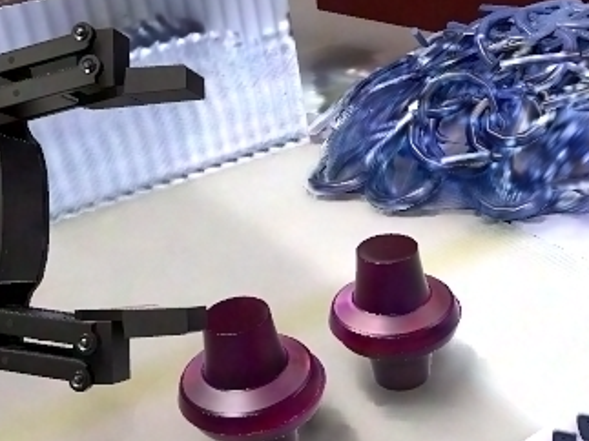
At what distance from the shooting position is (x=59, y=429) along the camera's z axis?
0.500 metres

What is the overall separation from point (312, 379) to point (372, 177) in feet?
1.113

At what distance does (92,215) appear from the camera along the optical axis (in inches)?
31.10

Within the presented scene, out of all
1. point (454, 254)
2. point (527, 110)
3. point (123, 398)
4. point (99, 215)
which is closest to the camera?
point (123, 398)

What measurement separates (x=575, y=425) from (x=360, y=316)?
133 millimetres

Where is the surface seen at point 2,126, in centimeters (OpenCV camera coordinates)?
(-9.3, -3.0, 25.5)

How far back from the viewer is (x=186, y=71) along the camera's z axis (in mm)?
227

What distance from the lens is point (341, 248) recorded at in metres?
0.659

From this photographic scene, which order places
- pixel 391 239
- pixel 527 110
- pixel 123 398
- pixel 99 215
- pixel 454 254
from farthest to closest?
pixel 99 215 > pixel 527 110 > pixel 454 254 > pixel 123 398 > pixel 391 239

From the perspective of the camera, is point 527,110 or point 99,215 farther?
point 99,215

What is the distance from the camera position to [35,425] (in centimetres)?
50.7

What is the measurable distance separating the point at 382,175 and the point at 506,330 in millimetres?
230

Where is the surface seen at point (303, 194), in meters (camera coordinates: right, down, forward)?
(0.009, -0.026, 0.768)

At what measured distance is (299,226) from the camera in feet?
2.316

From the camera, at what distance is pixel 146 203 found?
80.0 cm

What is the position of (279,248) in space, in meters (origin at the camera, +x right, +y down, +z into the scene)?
(-0.012, 0.024, 0.674)

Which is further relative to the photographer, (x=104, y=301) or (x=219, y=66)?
(x=219, y=66)

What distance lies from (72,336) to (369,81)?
26.05 inches

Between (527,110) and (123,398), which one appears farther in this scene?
(527,110)

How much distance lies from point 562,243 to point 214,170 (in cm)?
38.7

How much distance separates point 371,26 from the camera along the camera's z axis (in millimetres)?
1358

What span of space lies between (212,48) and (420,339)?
478 mm

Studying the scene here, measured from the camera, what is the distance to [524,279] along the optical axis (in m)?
0.578
